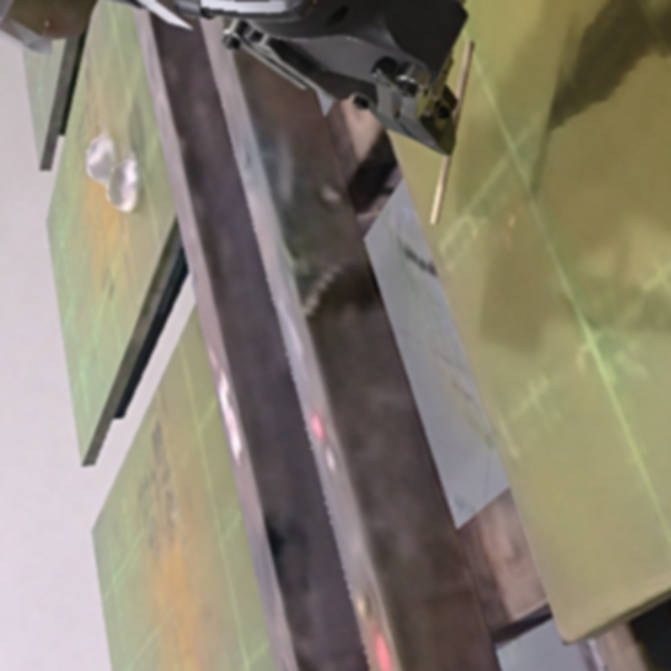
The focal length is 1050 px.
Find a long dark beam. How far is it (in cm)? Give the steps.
Pixel: (366, 473)
Opposite edges: (305, 419), (409, 386)
Span in the image = sqrt((409 - 305)^2 + (419 - 386)^2) = 109 px
Actual span: about 6.3 cm
Distance = focal length * actual span / span in the image = 1050 * 6.3 / 109 = 60.7 cm
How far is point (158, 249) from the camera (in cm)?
101.8
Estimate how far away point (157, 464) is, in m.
1.05
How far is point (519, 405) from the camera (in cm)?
48.8
